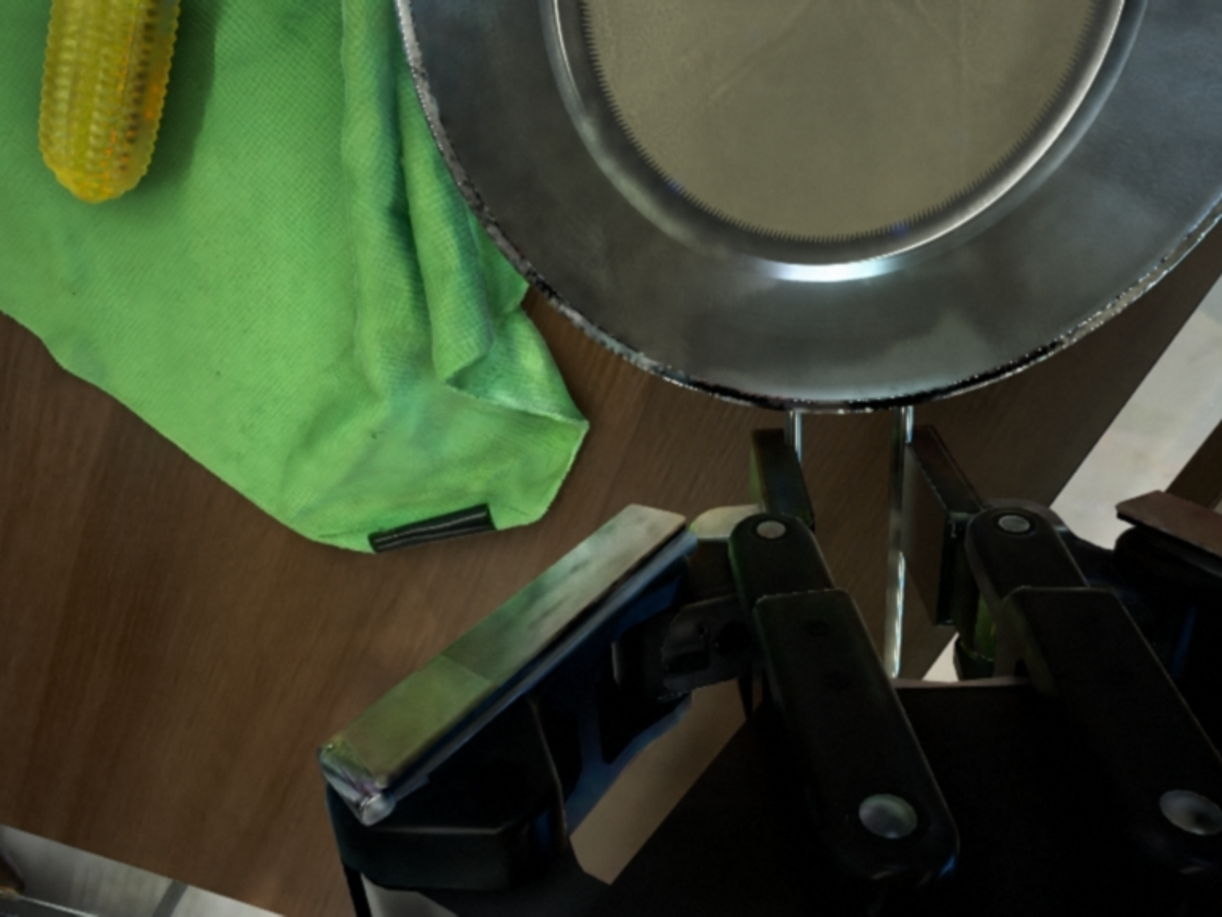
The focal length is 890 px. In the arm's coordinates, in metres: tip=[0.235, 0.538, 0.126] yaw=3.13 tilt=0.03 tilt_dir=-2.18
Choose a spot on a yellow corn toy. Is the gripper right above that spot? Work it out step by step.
Yellow corn toy: pixel (108, 109)
Where the gripper would land: (758, 290)
Offset right in the image ≈ -0.195 m
Offset up in the image ≈ 0.071 m
Image right, in the arm's axes = (cos(yaw), sin(yaw)) = (cos(3.13), sin(3.13)) = (-1.000, 0.012)
Image up, in the arm's axes = (-sin(yaw), cos(yaw)) = (-0.012, -1.000)
Move = offset right × image right + offset up × image up = -0.195 × (-1.000, 0.012) + 0.071 × (-0.012, -1.000) = (0.194, -0.073) m
Goal = tip + move = (0.235, 0.538) + (0.194, -0.073) = (0.429, 0.465) m
Distance to move = √(0.194² + (-0.073)²) = 0.207 m
Lined up (within 0.02 m)? 0.207 ≥ 0.02, so no
